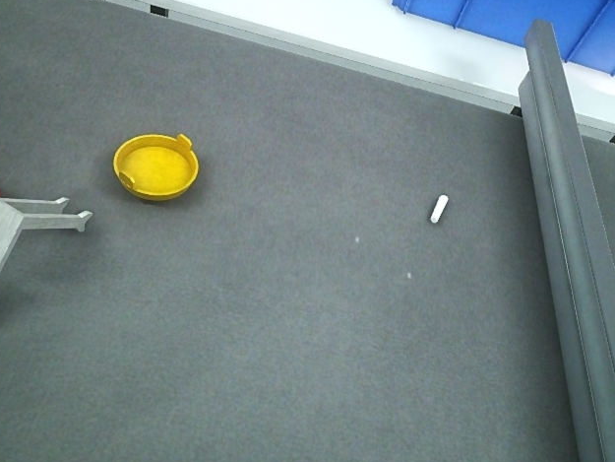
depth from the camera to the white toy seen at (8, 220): 483 mm
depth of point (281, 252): 629 mm
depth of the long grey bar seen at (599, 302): 580 mm
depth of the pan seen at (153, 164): 643 mm
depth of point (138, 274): 575 mm
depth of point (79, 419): 482 mm
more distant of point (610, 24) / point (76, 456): point (610, 24)
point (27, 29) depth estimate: 747 mm
